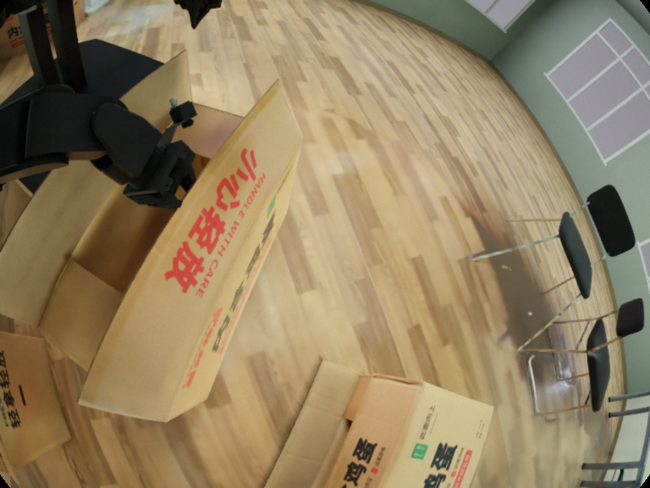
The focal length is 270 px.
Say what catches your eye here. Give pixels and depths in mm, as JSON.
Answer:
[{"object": "chair", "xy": [611, 206], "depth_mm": 887}]

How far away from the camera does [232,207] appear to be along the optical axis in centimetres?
40.2

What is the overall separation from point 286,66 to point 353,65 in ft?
1.691

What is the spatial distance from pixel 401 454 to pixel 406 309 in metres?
0.578

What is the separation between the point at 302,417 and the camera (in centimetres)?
68.8

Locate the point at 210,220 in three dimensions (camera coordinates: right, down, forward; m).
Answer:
(-0.160, -0.033, 0.361)

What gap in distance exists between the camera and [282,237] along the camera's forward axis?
90.5 cm

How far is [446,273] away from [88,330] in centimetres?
124.8

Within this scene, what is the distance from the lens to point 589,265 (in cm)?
102.3

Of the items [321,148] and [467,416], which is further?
[321,148]

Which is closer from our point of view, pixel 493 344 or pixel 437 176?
pixel 493 344

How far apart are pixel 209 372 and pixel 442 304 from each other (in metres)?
0.931

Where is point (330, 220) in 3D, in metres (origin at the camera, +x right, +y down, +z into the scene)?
(0.020, -0.085, 1.004)

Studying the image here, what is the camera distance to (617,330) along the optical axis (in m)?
0.713

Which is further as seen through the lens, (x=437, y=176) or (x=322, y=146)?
(x=437, y=176)

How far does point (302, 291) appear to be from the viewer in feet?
2.835

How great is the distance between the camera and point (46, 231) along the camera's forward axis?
278 millimetres

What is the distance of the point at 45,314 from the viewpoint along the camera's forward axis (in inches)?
11.55
